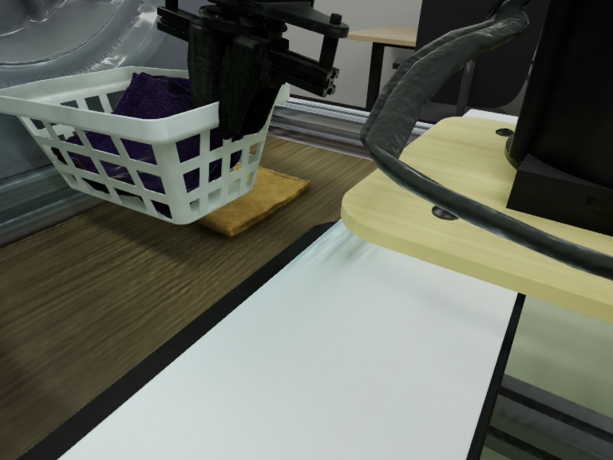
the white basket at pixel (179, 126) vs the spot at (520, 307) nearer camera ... The spot at (520, 307).
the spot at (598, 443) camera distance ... 276 mm.
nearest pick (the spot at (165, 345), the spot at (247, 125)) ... The spot at (165, 345).
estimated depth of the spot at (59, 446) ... 76 mm.
